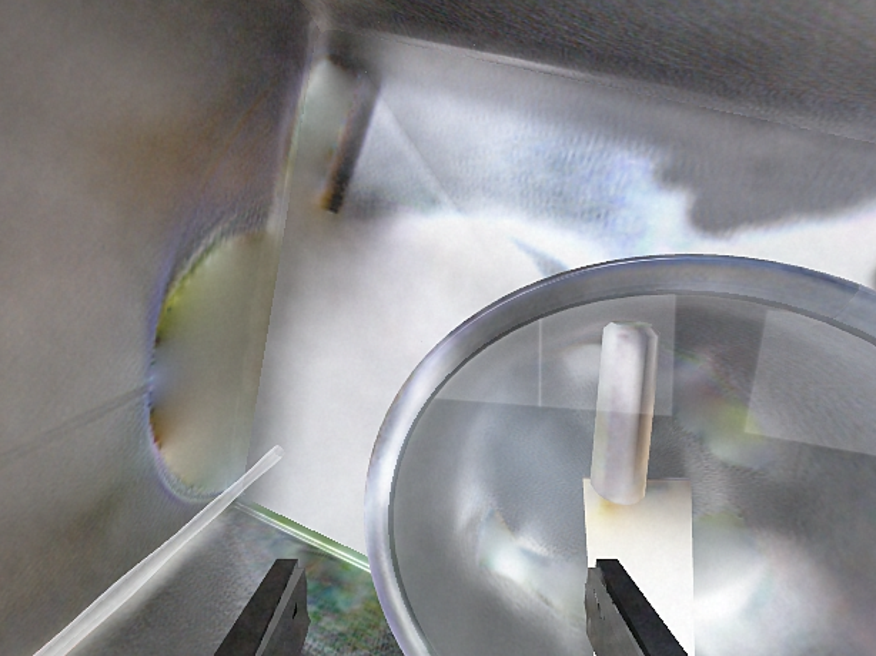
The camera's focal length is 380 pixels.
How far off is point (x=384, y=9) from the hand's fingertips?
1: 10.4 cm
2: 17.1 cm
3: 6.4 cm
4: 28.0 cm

4

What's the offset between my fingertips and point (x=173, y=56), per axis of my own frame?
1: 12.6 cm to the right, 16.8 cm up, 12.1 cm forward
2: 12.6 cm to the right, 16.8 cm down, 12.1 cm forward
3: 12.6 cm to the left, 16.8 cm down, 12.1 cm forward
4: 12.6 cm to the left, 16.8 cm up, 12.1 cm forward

4

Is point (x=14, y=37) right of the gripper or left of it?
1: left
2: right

1

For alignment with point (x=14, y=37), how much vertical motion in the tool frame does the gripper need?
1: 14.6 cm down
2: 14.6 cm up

2

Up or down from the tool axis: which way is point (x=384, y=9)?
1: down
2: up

2

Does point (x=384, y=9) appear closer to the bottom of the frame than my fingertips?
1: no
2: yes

1

